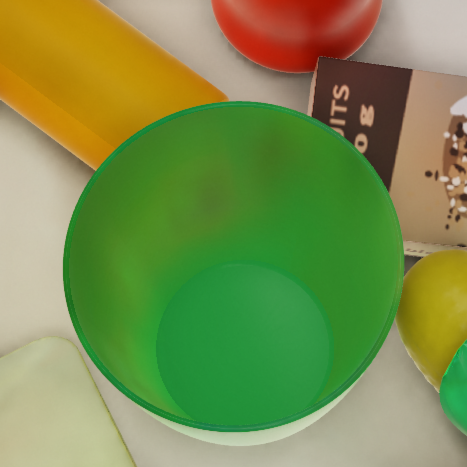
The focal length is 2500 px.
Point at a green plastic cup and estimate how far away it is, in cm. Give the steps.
Location: (284, 311)
Endpoints: (132, 401), (335, 131)
Span in the image = sqrt((335 - 132)^2 + (401 - 131)^2) = 338 px
Real span: about 8.2 cm
Depth = focal length * real span / span in the image = 2500 * 8.2 / 338 = 60.7 cm
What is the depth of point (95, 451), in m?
0.627
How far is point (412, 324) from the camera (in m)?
0.609
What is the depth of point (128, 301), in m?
0.616
